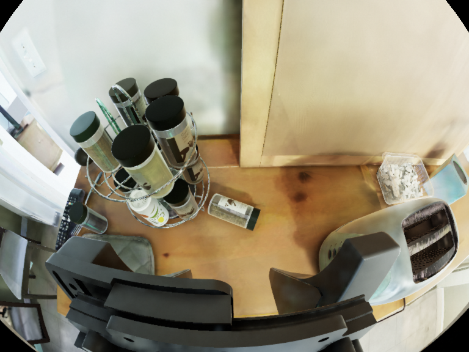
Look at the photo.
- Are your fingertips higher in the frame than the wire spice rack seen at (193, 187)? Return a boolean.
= false
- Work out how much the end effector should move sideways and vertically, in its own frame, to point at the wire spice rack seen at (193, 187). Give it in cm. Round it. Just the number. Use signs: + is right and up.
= -8, -3
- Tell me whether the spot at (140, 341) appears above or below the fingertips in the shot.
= below
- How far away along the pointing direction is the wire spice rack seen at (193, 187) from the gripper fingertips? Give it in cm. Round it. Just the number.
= 25
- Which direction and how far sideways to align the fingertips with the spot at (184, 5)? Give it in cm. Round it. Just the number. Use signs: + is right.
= -7
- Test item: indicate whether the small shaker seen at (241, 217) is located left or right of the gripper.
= right
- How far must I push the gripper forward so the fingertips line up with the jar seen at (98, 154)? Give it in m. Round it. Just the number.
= 0.10
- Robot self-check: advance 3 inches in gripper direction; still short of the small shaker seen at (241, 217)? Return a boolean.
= true
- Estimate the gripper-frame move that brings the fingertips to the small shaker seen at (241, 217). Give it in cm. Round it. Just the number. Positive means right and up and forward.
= 2, -6, 17
